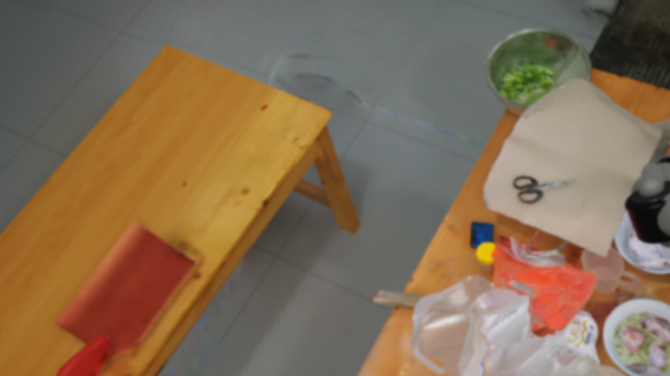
What is the width of the white plastic bag at pixel (464, 322)? Use feet.
0.7

Which of the beige sheet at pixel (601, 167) and the flat red square at pixel (128, 286) is at the greater distance from the camera?
flat red square

What is the distance between the camera and the white plastic bag at pixel (464, 322)? Use feet.
4.9

